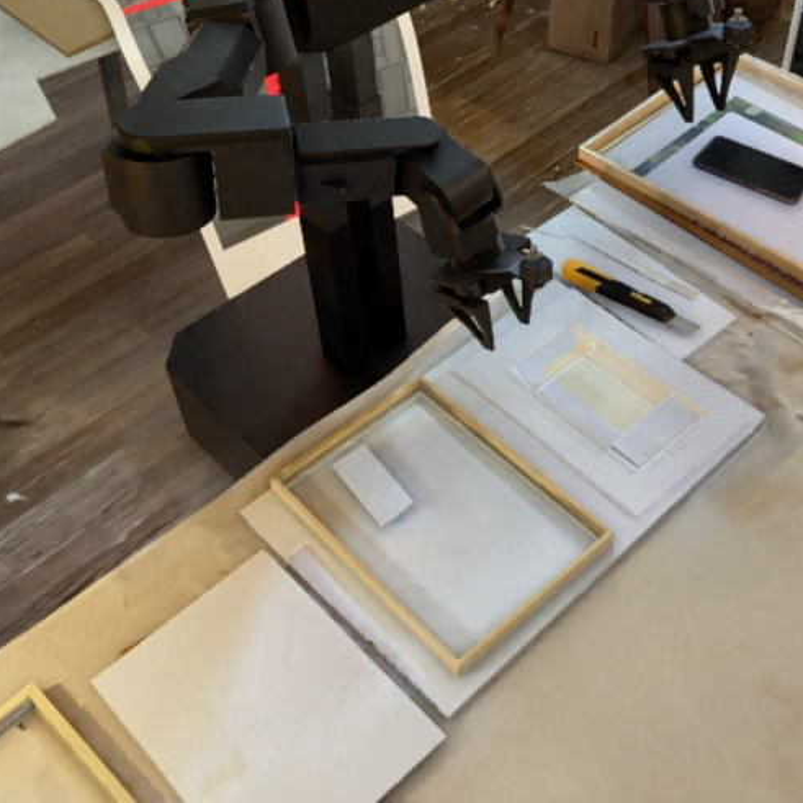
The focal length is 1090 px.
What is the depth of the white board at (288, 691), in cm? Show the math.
Real size ≈ 19.2 cm
Edge pixels: (178, 793), (348, 636)
Size in the image = √((348 - 178)² + (793 - 636)²) = 231 px
Distance from the camera = focal length · real size / size in the image = 1090 · 19.2 / 231 = 90.6 cm
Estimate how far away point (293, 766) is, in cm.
92.6
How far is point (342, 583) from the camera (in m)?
1.060
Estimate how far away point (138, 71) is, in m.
2.144
